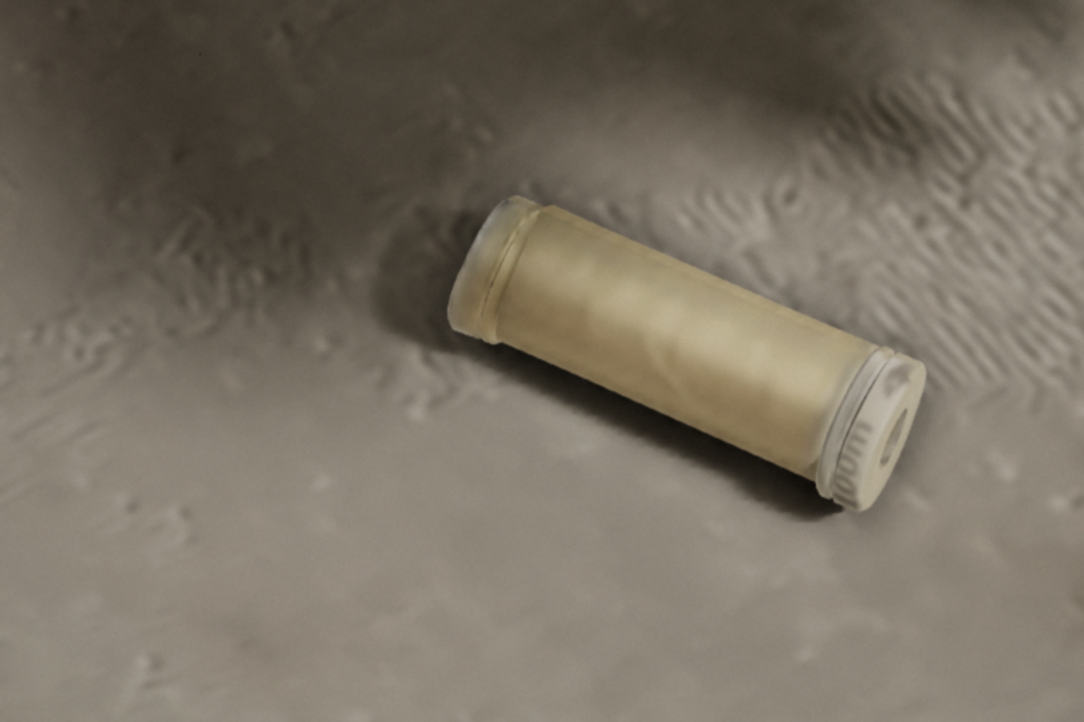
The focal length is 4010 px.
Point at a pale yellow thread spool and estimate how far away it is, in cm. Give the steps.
Position in the image: (864, 413)
Opposite edges: (470, 247), (904, 444)
Size in the image = √((904 − 470)² + (444 − 247)²) = 477 px
True size ≈ 5.3 cm
Depth = focal length × true size / size in the image = 4010 × 5.3 / 477 = 44.6 cm
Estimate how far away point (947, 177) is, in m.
0.463
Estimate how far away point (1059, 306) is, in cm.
45.7
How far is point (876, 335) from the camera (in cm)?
45.9
